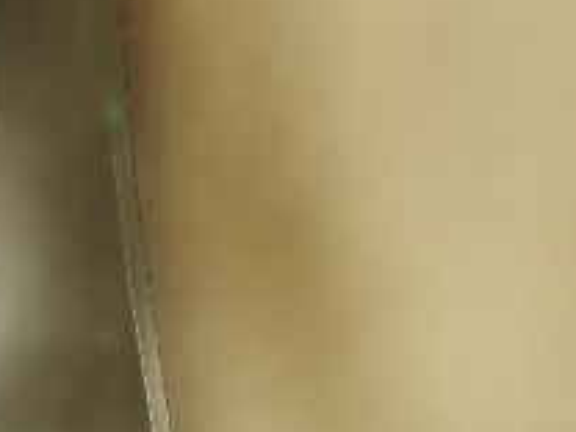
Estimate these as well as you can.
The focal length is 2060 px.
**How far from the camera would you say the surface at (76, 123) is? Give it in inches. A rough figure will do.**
approx. 5 inches

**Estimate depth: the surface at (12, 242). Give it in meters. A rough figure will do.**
approx. 0.12 meters

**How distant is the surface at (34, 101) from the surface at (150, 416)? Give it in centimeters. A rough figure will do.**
approx. 2 centimeters

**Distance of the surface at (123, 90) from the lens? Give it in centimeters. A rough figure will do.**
approx. 12 centimeters

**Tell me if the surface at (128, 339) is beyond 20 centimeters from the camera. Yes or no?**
no

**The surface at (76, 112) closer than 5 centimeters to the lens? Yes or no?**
no

